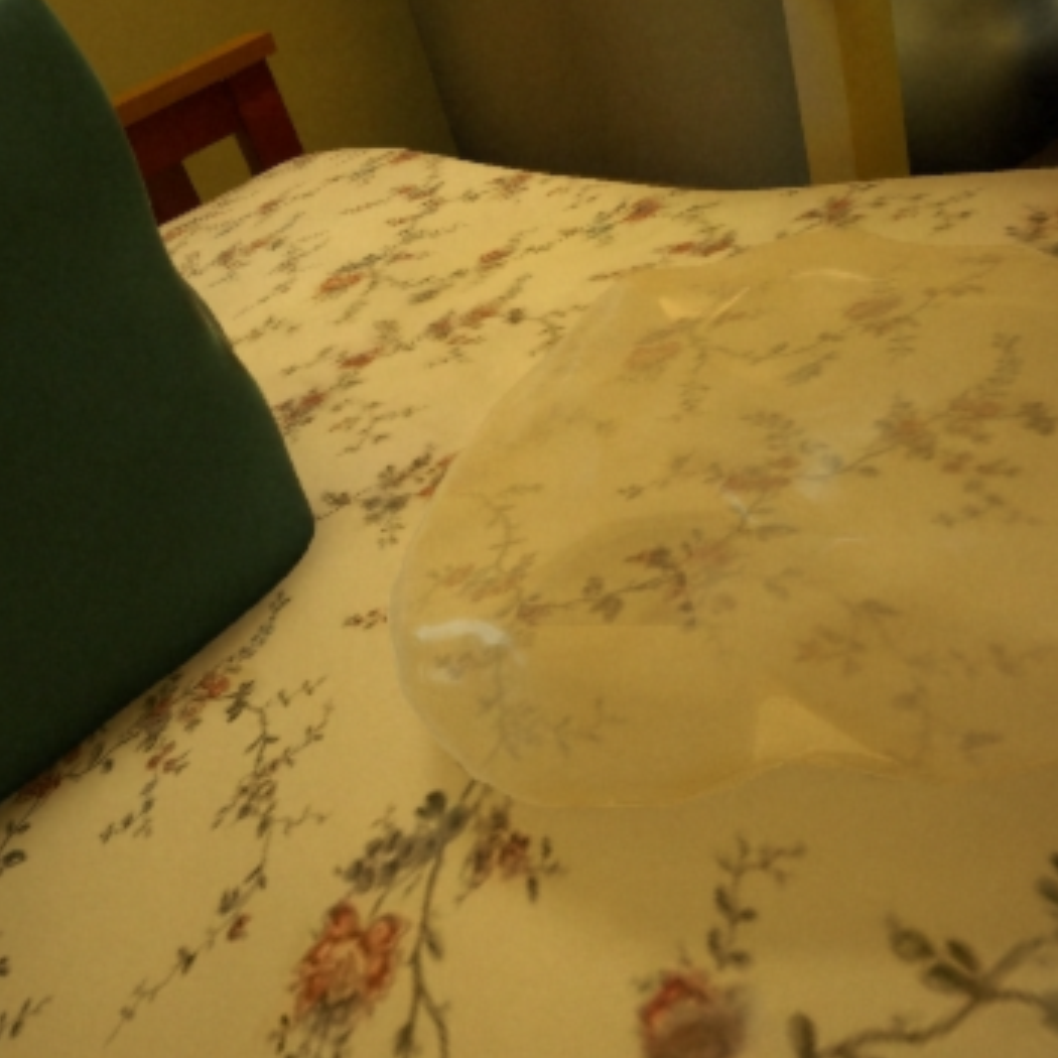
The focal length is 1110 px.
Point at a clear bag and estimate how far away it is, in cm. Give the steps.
Location: (569, 581)
Edges: (790, 236), (790, 764)
Apparent size = 764 − 236 = 528 px
Actual size ≈ 12.6 cm
Distance = focal length × actual size ÷ apparent size = 1110 × 12.6 ÷ 528 = 26.5 cm
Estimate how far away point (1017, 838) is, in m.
0.272
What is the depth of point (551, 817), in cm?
32.9
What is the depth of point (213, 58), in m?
1.123
